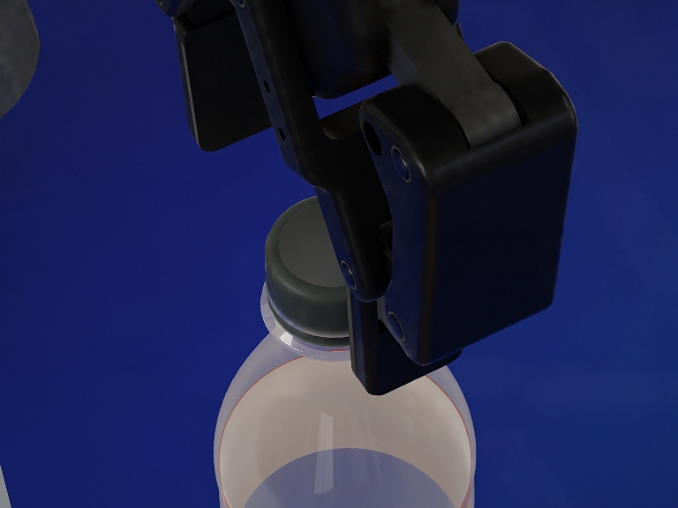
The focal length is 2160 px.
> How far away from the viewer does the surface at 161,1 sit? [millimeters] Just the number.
426
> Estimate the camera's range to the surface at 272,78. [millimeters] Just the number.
360
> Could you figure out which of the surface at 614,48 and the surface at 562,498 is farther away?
surface at 614,48
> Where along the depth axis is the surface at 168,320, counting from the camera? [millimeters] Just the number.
747
